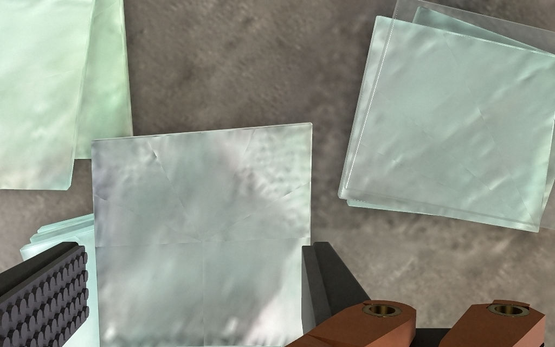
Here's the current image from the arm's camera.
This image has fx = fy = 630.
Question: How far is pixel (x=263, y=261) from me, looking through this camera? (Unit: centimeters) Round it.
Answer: 19 centimeters

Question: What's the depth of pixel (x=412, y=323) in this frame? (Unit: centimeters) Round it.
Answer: 9 centimeters

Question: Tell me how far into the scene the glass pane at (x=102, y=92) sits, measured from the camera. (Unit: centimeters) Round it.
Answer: 20 centimeters

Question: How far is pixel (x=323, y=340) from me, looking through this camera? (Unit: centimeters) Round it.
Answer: 8 centimeters

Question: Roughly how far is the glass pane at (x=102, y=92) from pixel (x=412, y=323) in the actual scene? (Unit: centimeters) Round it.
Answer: 14 centimeters

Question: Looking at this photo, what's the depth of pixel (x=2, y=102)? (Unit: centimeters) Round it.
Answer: 19 centimeters

